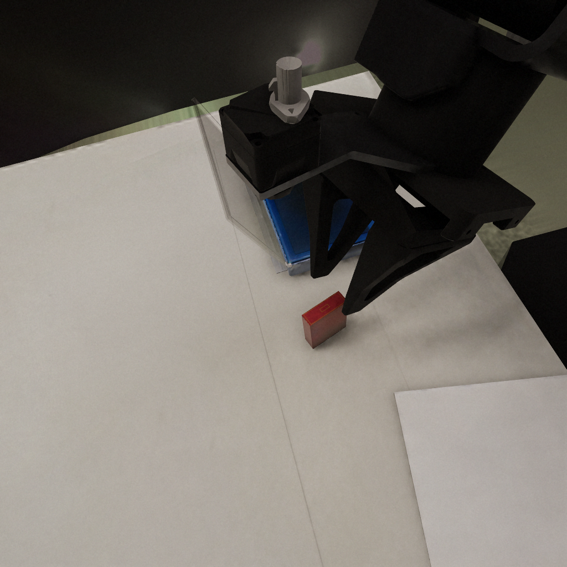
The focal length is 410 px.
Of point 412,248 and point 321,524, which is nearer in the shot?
point 412,248

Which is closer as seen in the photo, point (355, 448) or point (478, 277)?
point (355, 448)

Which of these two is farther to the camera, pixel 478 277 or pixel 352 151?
pixel 478 277

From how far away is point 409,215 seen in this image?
17.1 cm

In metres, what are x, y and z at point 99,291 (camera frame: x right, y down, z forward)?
(-0.162, 0.007, 0.360)

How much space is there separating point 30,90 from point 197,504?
1367 millimetres

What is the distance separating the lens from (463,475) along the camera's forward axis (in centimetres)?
25.6

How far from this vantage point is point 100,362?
1.066 feet

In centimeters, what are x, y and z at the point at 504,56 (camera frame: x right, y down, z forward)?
(7.3, -7.5, 13.5)

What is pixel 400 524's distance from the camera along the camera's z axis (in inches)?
9.80

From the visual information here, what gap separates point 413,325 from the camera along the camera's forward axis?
1.028 ft

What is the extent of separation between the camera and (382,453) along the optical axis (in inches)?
10.63

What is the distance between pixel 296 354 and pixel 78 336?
0.18 m

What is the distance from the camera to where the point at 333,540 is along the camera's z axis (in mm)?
248

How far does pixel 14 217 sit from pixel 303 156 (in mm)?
402

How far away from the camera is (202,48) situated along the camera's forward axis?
49.94 inches

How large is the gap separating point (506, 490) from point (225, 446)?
181 millimetres
